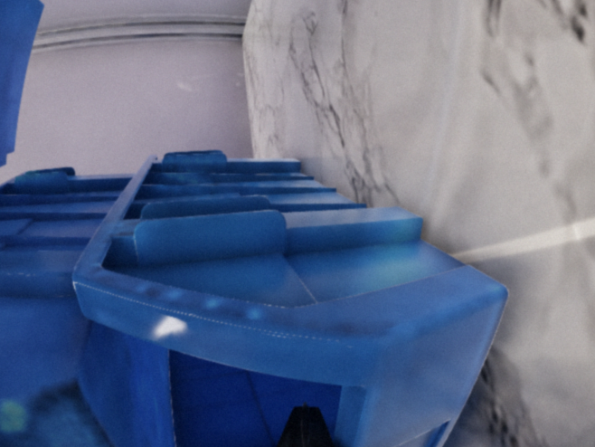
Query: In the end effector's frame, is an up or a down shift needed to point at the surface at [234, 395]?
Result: down
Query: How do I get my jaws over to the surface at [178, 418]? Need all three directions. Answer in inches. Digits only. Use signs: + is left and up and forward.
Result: [+3.1, -3.4, +2.2]
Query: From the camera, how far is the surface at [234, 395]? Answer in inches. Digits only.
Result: 7.2
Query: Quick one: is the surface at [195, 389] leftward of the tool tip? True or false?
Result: True.
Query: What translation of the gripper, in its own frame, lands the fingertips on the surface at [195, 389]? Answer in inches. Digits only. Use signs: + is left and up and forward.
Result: [+2.9, -3.4, +3.2]
